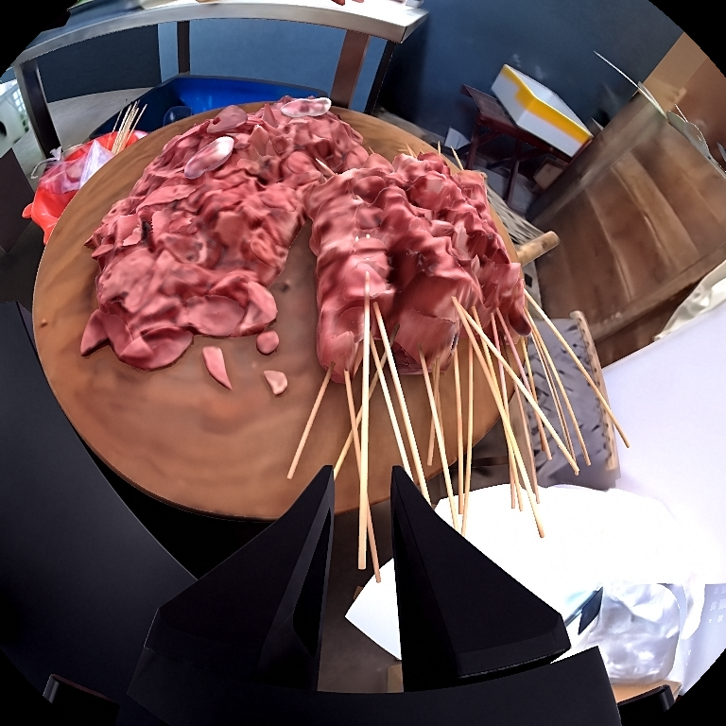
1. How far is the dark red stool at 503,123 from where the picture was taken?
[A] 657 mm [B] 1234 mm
[A]
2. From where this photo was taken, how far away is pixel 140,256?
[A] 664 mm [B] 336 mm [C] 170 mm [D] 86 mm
[C]
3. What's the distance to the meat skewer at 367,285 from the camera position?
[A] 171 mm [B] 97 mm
[A]
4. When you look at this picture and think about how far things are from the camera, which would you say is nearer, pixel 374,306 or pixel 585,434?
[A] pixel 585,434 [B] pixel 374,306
[B]
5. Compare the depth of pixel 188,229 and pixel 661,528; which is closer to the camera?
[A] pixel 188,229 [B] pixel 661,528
[A]
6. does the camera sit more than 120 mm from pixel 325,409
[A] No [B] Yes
[B]
